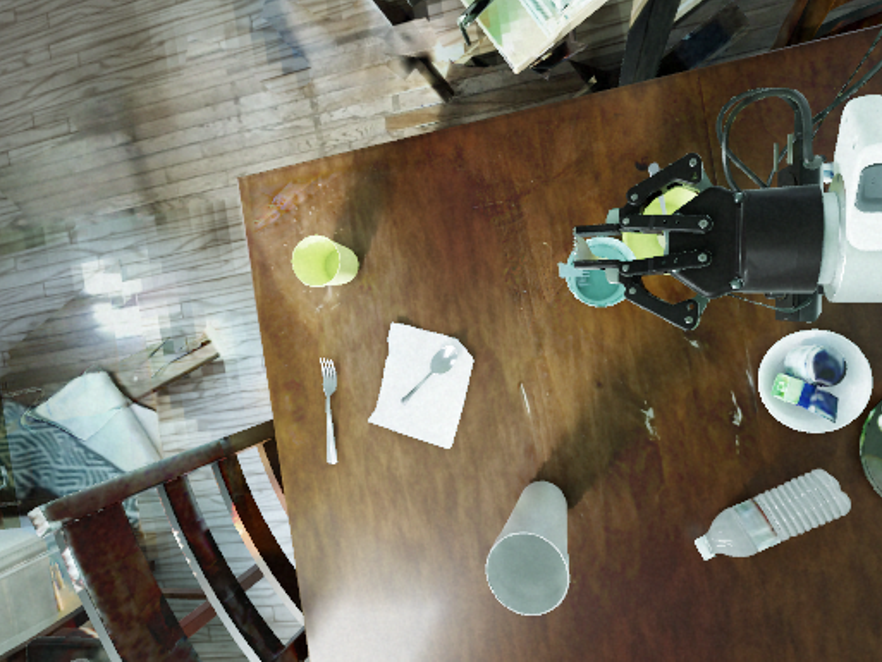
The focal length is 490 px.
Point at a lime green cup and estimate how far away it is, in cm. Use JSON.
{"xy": [318, 253], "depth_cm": 78.9}
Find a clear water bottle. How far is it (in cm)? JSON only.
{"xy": [759, 514], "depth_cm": 65.4}
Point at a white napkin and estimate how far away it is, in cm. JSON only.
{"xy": [444, 392], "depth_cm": 78.1}
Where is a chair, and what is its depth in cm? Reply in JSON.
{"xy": [109, 590], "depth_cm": 71.5}
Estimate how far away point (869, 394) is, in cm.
64.3
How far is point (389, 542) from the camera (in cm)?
80.5
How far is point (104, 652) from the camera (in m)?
1.252
